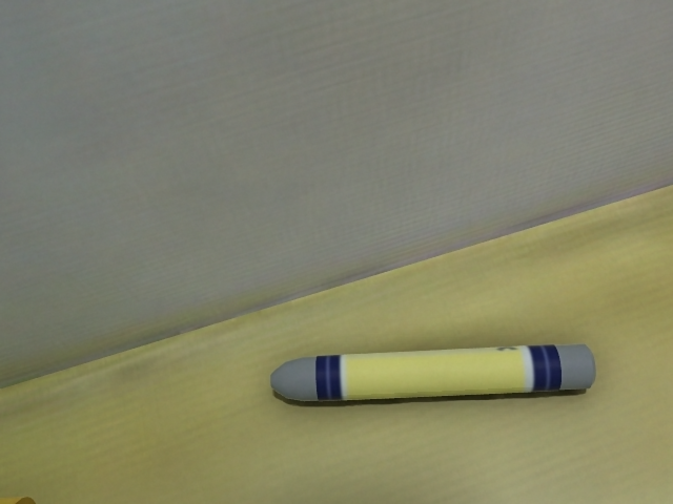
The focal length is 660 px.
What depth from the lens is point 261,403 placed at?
156 mm

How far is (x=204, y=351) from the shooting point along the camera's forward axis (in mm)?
164

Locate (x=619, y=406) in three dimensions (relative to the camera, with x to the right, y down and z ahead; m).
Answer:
(0.064, 0.035, 0.148)

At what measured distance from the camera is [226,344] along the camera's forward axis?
0.164 m

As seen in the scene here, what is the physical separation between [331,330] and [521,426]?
50 mm

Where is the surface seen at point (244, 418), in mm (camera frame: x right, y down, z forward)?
(-22, 39, 154)

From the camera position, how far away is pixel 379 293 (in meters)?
0.169

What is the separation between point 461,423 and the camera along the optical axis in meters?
0.149

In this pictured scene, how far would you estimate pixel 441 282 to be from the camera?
16.9 cm

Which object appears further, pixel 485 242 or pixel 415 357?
pixel 485 242

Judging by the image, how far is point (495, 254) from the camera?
172 millimetres

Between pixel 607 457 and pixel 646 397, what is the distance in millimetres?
17

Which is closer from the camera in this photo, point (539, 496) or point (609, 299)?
point (539, 496)

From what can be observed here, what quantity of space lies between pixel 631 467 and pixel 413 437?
0.153ft

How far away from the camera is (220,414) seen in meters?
0.155

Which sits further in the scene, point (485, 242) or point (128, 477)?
point (485, 242)

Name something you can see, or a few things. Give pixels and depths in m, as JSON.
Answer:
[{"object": "gray crayon", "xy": [562, 360], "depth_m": 0.144}]

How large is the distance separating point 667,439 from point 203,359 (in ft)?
0.354
